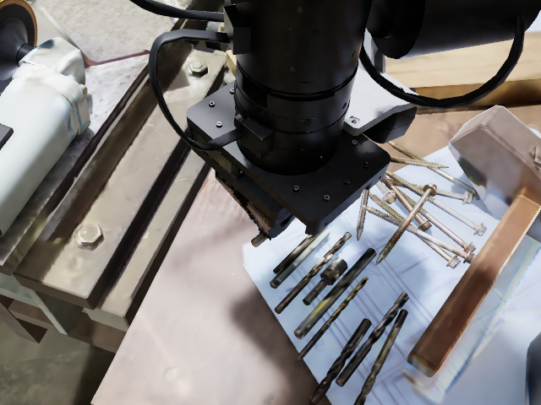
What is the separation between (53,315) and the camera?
0.594 m

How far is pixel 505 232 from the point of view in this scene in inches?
15.57

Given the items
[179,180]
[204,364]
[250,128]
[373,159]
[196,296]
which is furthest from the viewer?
[179,180]

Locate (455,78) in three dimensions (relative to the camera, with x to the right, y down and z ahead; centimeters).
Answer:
(18.0, -12.1, 50.7)

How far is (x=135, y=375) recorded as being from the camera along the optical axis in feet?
1.197

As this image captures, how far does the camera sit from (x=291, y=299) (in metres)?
0.394

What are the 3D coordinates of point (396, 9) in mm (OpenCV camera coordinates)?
(52, -79, 214)

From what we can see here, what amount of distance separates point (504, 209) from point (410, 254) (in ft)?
0.297

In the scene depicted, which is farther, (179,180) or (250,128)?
(179,180)

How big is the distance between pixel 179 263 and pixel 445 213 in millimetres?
231

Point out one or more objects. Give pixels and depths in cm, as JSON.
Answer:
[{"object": "grey-brown block", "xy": [501, 143], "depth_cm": 39.8}, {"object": "roofing screw", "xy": [450, 232], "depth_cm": 43.0}]

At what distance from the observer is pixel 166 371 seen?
36.7 centimetres

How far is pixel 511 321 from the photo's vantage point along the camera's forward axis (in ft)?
1.305

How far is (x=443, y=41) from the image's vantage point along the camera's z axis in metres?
0.222

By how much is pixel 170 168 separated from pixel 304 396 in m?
0.318

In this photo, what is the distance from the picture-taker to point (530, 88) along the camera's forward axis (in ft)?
1.716

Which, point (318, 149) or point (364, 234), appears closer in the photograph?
point (318, 149)

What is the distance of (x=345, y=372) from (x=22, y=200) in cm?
29.4
